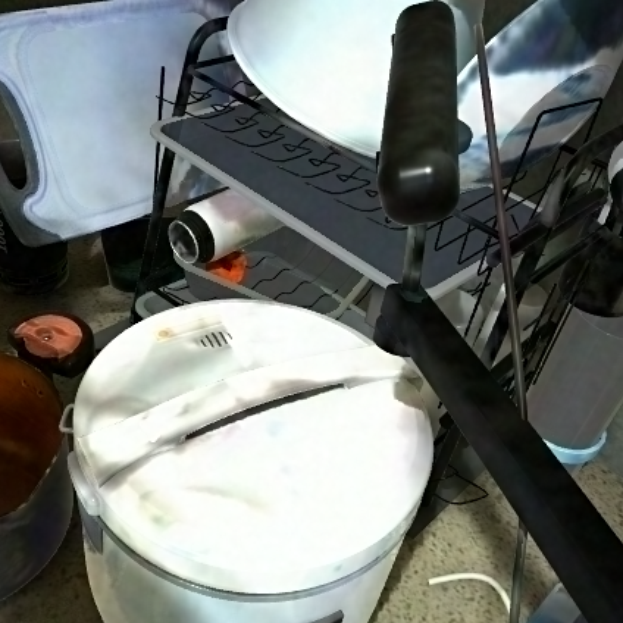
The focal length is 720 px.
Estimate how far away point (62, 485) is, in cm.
64.1
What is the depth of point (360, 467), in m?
0.487
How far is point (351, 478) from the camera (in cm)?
48.0
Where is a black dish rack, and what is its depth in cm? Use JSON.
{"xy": [244, 157], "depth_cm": 77.7}
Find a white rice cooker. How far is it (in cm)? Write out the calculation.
Location: (293, 473)
Edges: (60, 423), (390, 568)
Apparent size = sqrt((390 - 60)^2 + (568 - 423)^2) = 360 px
Physical size ≈ 25.8 cm
Distance = focal length * physical size / apparent size = 720 * 25.8 / 360 = 51.6 cm
